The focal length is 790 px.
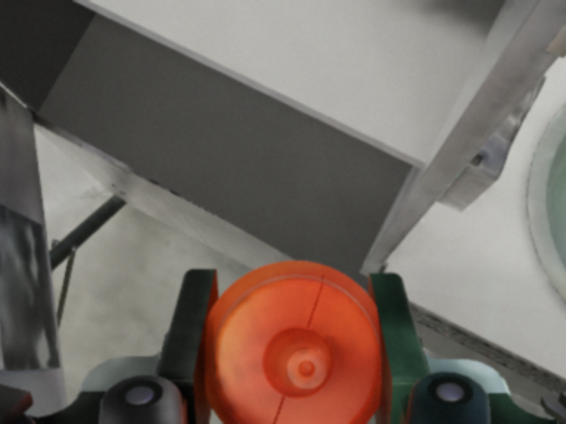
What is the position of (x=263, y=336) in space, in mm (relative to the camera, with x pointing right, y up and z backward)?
(-3, -21, -134)

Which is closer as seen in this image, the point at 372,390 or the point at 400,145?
the point at 372,390

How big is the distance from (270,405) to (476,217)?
31.6 cm

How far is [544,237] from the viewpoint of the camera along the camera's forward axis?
1.386 ft

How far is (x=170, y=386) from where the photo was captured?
120mm

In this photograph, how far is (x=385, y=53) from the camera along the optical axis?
0.277m

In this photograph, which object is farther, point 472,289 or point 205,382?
point 472,289

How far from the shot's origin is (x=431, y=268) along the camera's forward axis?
0.425m

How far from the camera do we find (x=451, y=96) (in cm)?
27.4

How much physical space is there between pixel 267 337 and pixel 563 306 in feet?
1.062

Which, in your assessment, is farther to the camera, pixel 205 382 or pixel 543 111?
pixel 543 111

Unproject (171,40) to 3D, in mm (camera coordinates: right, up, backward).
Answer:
(-39, 61, -280)

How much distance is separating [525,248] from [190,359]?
12.96 inches

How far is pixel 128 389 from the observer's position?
4.71 inches

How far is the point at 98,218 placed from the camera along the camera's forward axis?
0.769 meters

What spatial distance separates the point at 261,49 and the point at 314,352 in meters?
0.179

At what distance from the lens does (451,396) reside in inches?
4.56
